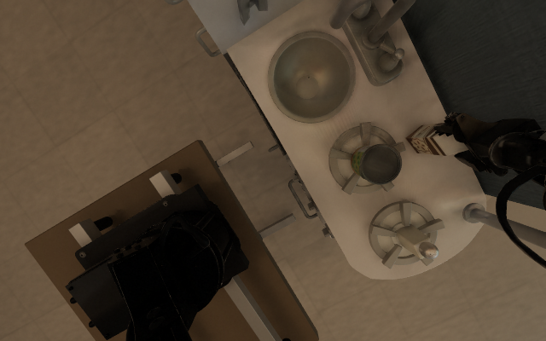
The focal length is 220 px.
### What's the camera depth reading for the door handle near <198, 37>? A rough figure will do.
It's roughly 41 cm from the lens.

### What's the camera depth reading for the sink bowl near <307, 62>? A rough figure will do.
It's roughly 45 cm from the lens.

### What's the camera depth reading for the spout near <395, 11>? A rough figure will do.
It's roughly 29 cm from the lens.

### What's the camera depth reading for the spot at pixel <373, 79>? A rough figure will do.
It's roughly 39 cm from the lens.

### What's the camera depth reading for the container near <423, 248>? A rough figure will do.
It's roughly 36 cm from the lens.

### What's the camera depth reading for the tap handle near <396, 54>? A rough figure will do.
It's roughly 34 cm from the lens.

### How much farther away does the spot at pixel <233, 315> sit than the spot at pixel <502, 72>? A rough figure will do.
It's 9 cm farther away.

### Measured from the camera, is the can near <365, 159> farther than the spot at pixel <316, 171>?
no

